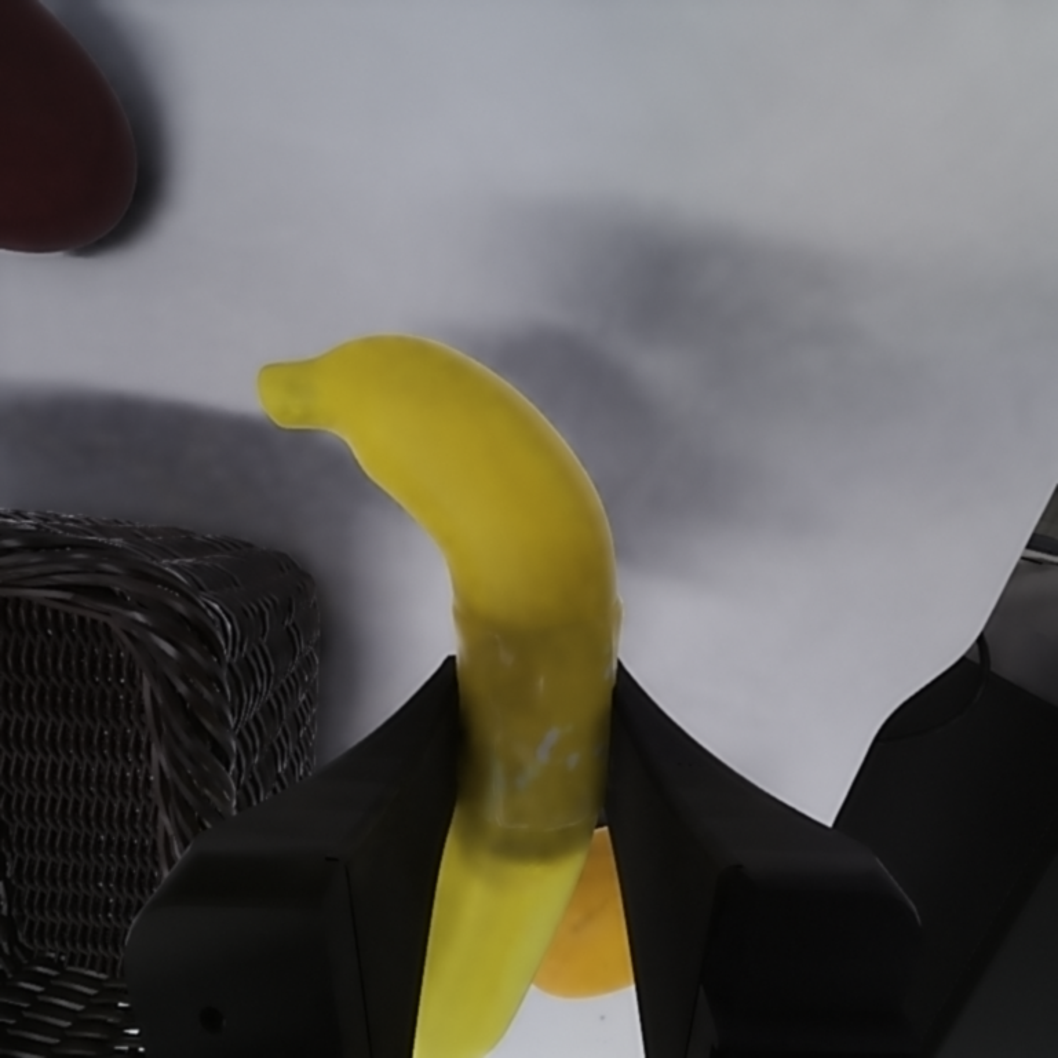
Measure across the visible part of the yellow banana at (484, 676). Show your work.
Actual span ≈ 12.7 cm
Endpoints: (404, 334), (548, 947)
Span in the image = √((548 − 404)² + (947 − 334)²) = 630 px
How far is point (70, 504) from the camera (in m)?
0.196
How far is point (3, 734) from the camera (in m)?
0.202
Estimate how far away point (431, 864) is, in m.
0.081
